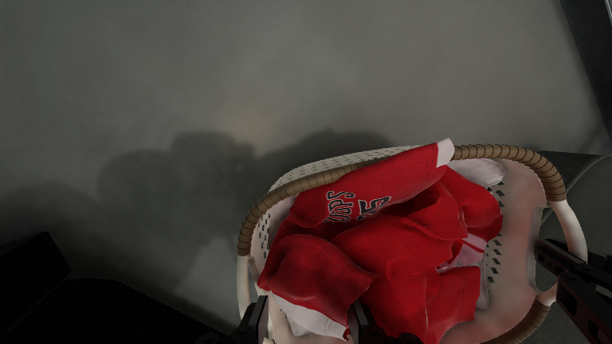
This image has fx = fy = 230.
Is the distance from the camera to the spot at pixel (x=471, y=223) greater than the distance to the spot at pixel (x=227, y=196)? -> no
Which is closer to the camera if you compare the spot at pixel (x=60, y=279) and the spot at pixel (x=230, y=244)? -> the spot at pixel (x=60, y=279)
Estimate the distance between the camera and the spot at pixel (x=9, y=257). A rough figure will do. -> approx. 0.20 metres
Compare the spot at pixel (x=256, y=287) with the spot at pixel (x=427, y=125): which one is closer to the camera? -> the spot at pixel (x=256, y=287)
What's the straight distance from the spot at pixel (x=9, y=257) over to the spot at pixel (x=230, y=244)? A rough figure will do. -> approx. 0.20 metres
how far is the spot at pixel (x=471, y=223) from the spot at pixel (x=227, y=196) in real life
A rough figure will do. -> approx. 0.29 metres
